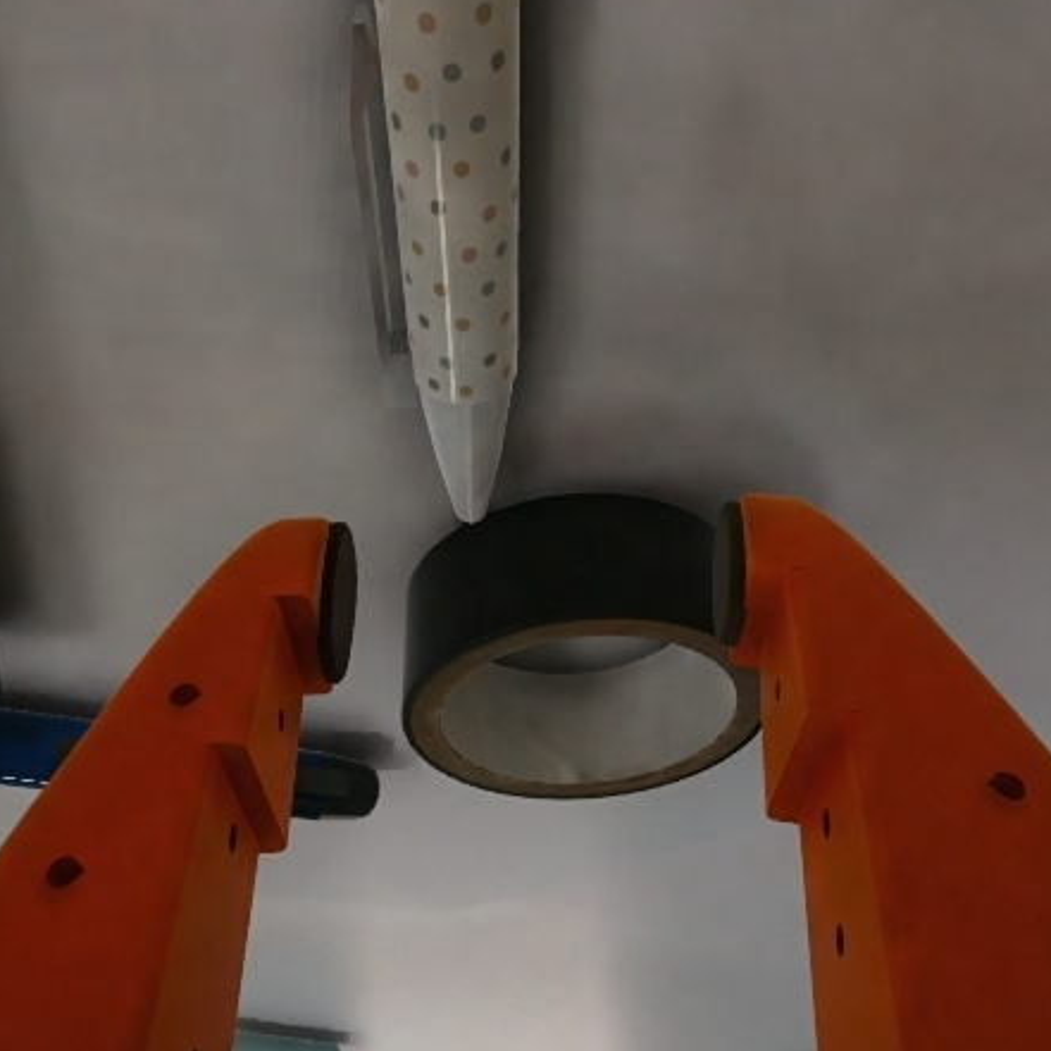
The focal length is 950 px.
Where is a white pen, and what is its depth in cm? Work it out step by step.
Position in the image: (461, 48)
Opposite edges: (350, 113), (519, 113)
Span in pixels = 519 - 350 = 169 px
Physical span ~ 1.3 cm
Depth = focal length * physical span / span in pixels = 950 * 1.3 / 169 = 7.3 cm
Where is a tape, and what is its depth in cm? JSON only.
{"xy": [544, 725], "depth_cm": 13.9}
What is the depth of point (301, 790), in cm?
14.9
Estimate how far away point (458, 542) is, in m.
0.12
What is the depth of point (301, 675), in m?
0.06
